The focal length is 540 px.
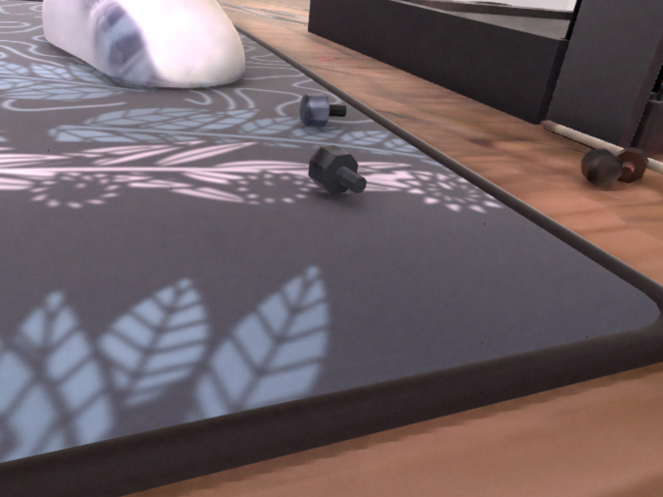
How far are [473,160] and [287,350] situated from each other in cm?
11.9

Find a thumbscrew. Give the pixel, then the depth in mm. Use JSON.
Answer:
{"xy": [316, 108], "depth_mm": 170}

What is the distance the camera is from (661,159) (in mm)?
203

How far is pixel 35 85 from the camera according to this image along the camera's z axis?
7.26 inches

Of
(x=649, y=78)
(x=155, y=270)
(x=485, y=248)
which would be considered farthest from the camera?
(x=649, y=78)

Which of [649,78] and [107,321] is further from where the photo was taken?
[649,78]

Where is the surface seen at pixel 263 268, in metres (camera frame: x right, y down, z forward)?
(-0.012, 0.004, 0.097)

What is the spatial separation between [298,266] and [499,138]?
13.2cm

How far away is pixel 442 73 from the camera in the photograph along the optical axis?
27.5 centimetres

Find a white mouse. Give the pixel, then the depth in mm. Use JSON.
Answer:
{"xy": [108, 28], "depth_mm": 193}

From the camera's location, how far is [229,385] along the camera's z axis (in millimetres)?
70

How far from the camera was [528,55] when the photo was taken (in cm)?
22.6

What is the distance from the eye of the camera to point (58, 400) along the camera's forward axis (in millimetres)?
65

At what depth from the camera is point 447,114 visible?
0.23 metres

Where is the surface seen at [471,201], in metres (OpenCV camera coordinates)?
(0.035, -0.012, 0.137)

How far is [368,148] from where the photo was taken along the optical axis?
16.5 centimetres

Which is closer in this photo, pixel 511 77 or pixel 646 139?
pixel 646 139

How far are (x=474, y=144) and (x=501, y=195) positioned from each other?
0.06 meters

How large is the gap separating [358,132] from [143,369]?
0.12 m
